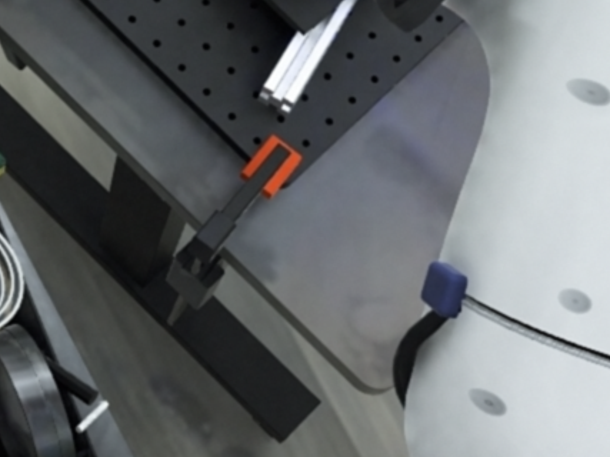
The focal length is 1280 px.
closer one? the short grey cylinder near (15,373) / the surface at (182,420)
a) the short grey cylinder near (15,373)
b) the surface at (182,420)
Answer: a
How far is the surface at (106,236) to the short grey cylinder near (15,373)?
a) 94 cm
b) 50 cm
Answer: a
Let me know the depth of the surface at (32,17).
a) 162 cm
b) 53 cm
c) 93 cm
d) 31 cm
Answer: c
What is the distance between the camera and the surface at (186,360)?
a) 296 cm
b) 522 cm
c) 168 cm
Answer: c
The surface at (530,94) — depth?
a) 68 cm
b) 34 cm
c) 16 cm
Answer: b
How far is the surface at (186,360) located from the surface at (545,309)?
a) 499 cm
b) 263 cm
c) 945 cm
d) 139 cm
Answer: d
